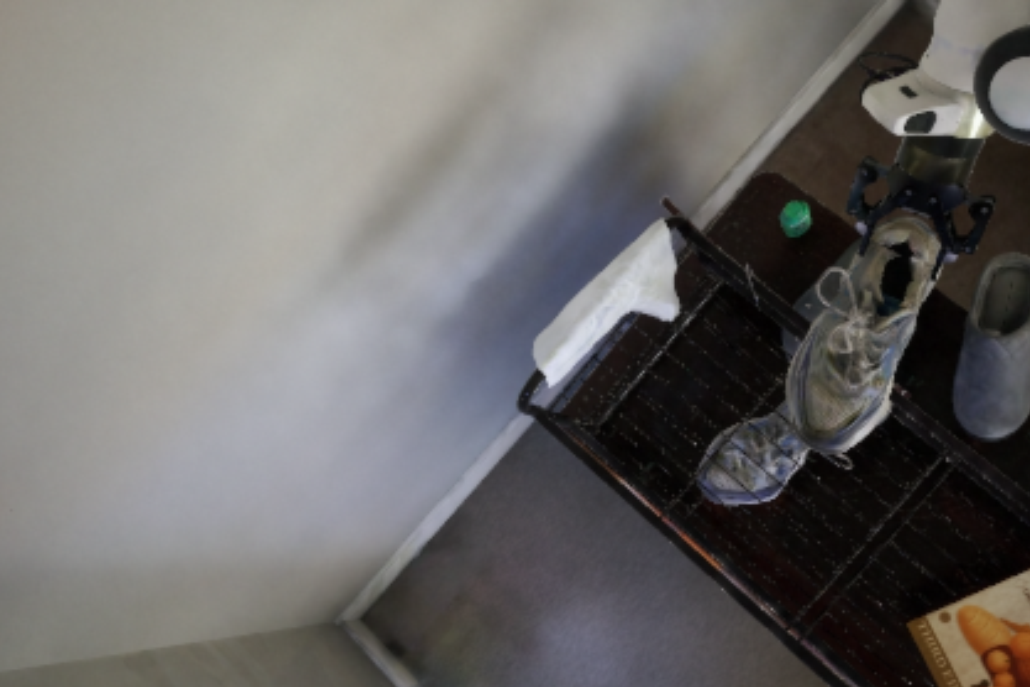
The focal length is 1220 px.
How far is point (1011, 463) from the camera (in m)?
1.623
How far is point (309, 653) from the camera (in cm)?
238.3
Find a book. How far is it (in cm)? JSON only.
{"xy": [991, 641], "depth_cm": 128.1}
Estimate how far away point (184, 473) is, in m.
1.624
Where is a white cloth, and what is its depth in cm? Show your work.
Location: (611, 297)
Endpoints: (546, 378), (673, 260)
Span in pixels = sqrt((673 - 546)^2 + (378 - 260)^2) = 173 px
Physical span: about 19.9 cm
Distance from the camera = focal length * physical span / span in pixels = 1220 * 19.9 / 173 = 140.3 cm
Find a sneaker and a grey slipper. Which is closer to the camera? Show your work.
Sneaker: at (853, 359), depth: about 129.3 cm
Grey slipper: at (989, 349), depth: about 156.9 cm
Depths: 129.3 < 156.9
Closer: sneaker
